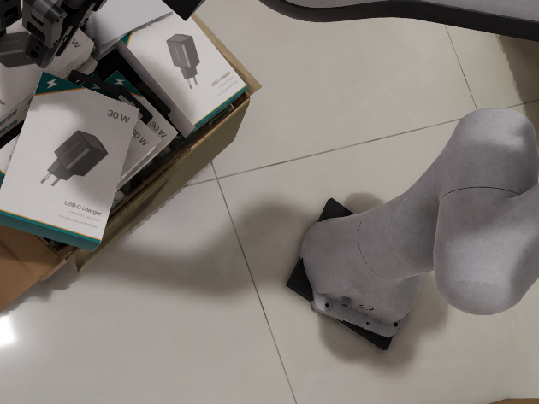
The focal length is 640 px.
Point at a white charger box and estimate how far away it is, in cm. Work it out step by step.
Location: (48, 153)
Endpoints: (43, 237), (91, 76)
Apparent size = sqrt((91 - 43)^2 + (237 - 76)^2) = 168 px
True size: about 17.2 cm
Distance = focal length * true size / apparent size = 640 * 17.2 / 168 = 65.5 cm
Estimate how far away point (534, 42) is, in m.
1.432
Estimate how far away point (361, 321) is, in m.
1.032
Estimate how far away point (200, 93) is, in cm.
78.6
